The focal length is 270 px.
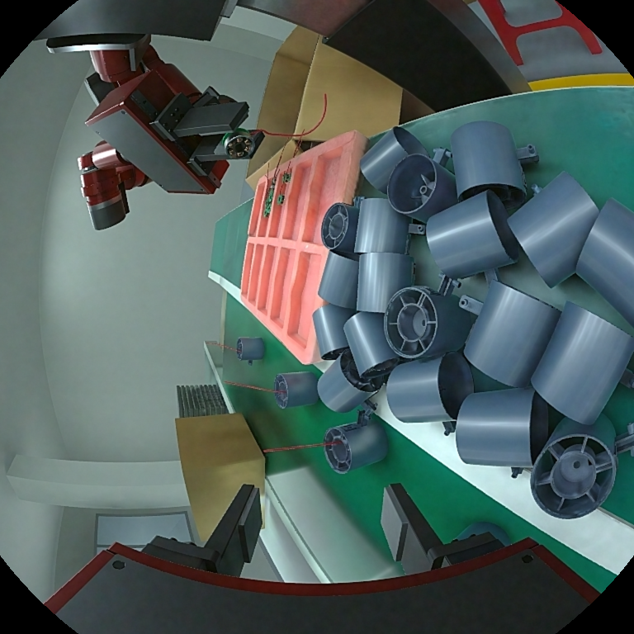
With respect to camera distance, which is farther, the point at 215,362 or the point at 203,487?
the point at 215,362

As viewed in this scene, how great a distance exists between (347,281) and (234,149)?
0.17m

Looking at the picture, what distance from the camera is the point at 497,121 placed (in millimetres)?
159

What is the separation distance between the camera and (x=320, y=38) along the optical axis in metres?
0.38

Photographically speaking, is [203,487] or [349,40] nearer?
[349,40]

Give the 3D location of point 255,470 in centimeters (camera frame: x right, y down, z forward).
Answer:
(-14.9, 37.1, 58.0)

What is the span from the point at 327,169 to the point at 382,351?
0.30 meters

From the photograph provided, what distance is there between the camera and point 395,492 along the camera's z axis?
4.65 inches

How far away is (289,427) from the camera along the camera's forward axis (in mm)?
494

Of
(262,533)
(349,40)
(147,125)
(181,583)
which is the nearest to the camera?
(181,583)

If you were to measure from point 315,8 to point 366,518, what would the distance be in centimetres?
66.7

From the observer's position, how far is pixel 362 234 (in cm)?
24.3

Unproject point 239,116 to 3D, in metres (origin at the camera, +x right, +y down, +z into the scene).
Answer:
(-0.057, -0.149, 0.160)

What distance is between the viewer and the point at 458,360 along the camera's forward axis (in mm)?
200

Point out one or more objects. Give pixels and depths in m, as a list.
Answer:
- grey fan housing (416, 309): 0.211 m

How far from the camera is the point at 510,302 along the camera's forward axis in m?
0.13

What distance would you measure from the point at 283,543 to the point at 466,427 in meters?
0.66

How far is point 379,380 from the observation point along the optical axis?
27.8 cm
